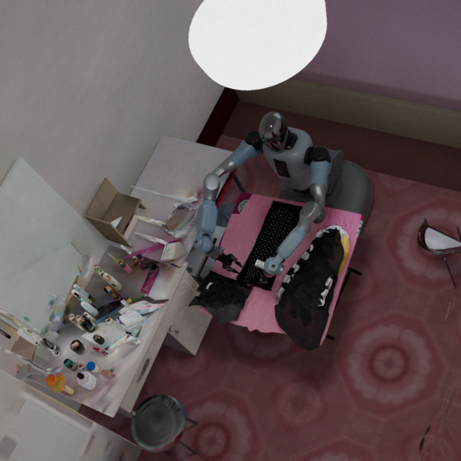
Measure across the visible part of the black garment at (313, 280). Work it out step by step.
Physical size ≈ 65.0 cm
Edge pixels: (292, 339), (331, 231)
Apparent size = sqrt((331 - 292)^2 + (339 - 231)^2) = 115 px
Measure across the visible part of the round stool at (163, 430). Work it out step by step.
Physical size ≈ 32.0 cm
Edge pixels: (163, 451), (165, 394)
Apparent size = sqrt((165 - 163)^2 + (451 - 394)^2) = 57 px
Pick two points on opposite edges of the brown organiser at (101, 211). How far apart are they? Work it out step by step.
Physical size ≈ 28.6 cm
Edge pixels: (104, 237), (128, 195)
Apparent size = sqrt((128 - 104)^2 + (237 - 195)^2) = 48 px
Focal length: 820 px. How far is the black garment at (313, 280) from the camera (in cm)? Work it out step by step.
Depth = focal length * physical size / apparent size = 820 * 65.0 / 115 = 463.5 cm
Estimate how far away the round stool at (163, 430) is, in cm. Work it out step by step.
Depth = focal length * physical size / apparent size = 820 * 32.0 / 57 = 460.4 cm
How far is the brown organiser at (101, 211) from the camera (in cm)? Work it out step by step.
Depth = focal length * physical size / apparent size = 820 * 28.6 / 48 = 488.6 cm
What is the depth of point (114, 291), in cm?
475.0
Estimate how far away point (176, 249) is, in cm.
471.9
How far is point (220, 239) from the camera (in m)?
5.115
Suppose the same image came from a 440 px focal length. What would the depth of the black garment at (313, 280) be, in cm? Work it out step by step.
Depth = focal length * physical size / apparent size = 440 * 65.0 / 115 = 248.7 cm
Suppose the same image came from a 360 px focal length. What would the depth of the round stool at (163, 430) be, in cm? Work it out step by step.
Depth = focal length * physical size / apparent size = 360 * 32.0 / 57 = 202.1 cm
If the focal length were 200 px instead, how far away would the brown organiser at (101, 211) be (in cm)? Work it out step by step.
Depth = focal length * physical size / apparent size = 200 * 28.6 / 48 = 119.2 cm
